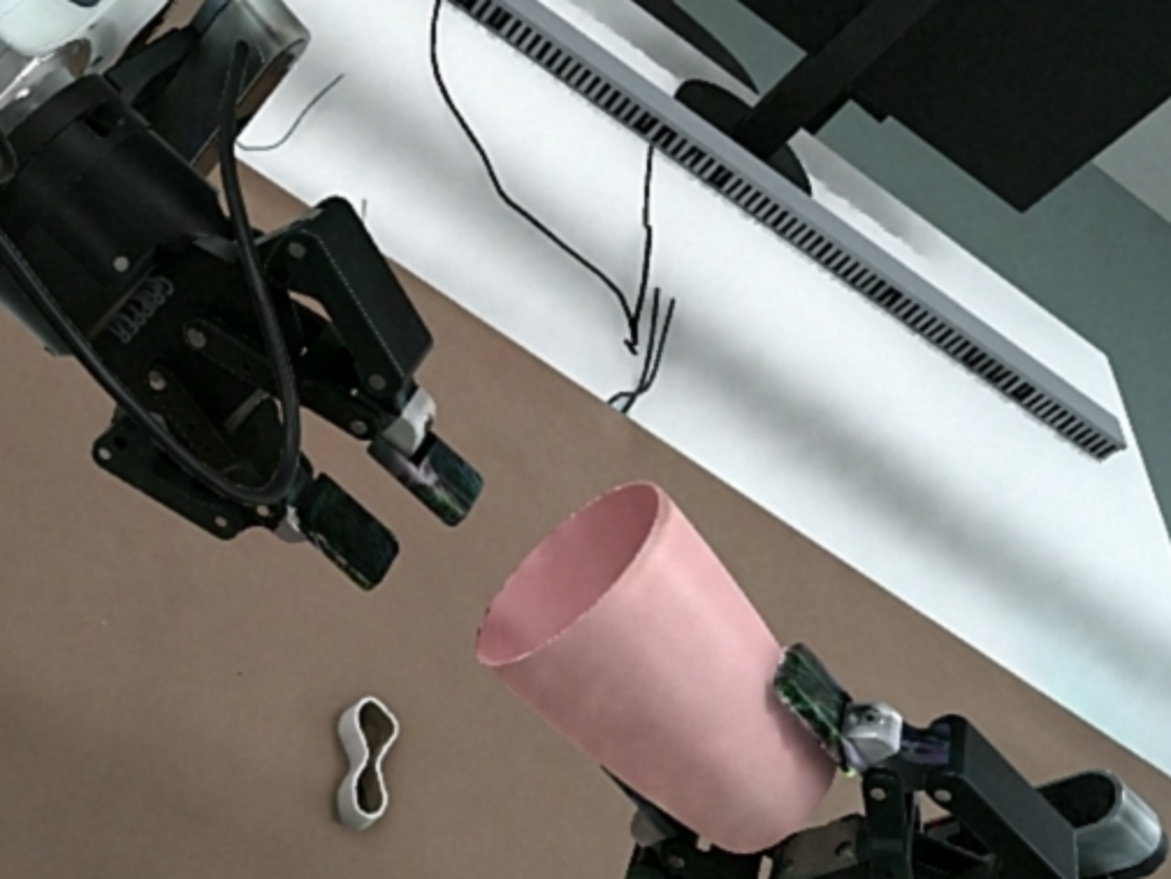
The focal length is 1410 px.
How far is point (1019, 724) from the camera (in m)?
1.158
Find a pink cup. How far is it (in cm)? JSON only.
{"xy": [578, 608], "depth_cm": 49.9}
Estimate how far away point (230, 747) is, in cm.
72.1
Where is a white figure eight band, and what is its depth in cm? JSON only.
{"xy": [355, 743], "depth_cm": 75.4}
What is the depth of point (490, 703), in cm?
84.1
